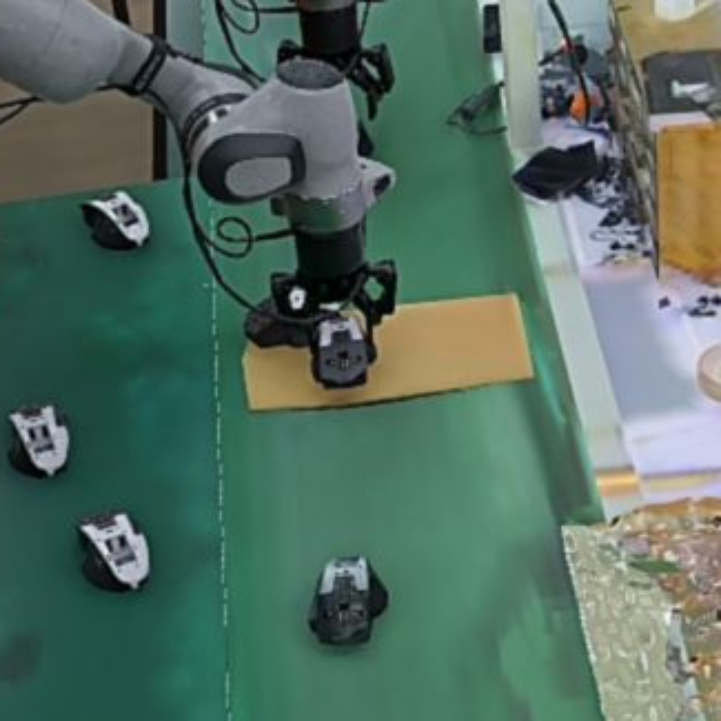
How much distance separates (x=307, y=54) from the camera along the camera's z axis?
2685 millimetres

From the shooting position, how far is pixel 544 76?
2887 millimetres

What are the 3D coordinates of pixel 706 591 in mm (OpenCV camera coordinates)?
(344, 229, 2052)

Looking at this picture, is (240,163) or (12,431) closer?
(240,163)

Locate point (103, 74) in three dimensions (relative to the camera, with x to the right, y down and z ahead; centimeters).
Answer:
(-25.4, -28.2, 205.6)

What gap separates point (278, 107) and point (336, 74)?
7.3cm

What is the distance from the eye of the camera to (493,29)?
294.4cm

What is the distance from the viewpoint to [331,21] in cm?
261.7

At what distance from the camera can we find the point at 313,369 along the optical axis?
2.360 meters

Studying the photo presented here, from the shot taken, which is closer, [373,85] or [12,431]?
[12,431]

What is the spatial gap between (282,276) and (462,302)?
273 millimetres

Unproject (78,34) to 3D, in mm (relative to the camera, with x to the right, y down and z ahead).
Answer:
(-272, -315, 2014)

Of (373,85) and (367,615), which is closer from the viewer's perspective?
(367,615)

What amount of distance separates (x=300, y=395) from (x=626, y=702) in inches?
24.67

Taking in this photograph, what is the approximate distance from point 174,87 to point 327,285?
10.91 inches

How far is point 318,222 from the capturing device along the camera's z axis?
221.8 cm

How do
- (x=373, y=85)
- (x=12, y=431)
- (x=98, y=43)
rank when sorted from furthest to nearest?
(x=373, y=85) > (x=12, y=431) > (x=98, y=43)

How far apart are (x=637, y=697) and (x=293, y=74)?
0.728m

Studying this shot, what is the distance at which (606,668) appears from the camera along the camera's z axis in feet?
6.385

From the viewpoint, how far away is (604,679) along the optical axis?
194.1 centimetres

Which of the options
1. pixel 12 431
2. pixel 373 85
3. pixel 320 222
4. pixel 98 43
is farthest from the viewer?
pixel 373 85

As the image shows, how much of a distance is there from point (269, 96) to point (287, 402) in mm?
394

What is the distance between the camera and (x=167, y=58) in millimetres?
2187
